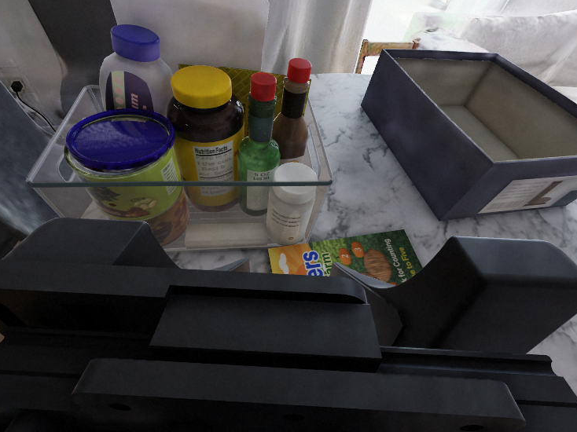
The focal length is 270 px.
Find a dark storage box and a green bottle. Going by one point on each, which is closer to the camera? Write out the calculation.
Dark storage box: pixel (439, 125), depth: about 38.4 cm
Green bottle: pixel (256, 151), depth: about 28.6 cm
Comparison: 28.6 < 38.4
Closer to the camera: green bottle
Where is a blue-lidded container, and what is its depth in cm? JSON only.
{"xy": [113, 142], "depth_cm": 24.0}
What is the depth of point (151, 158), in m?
0.232
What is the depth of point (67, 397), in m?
0.034
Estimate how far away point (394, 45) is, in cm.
125.9
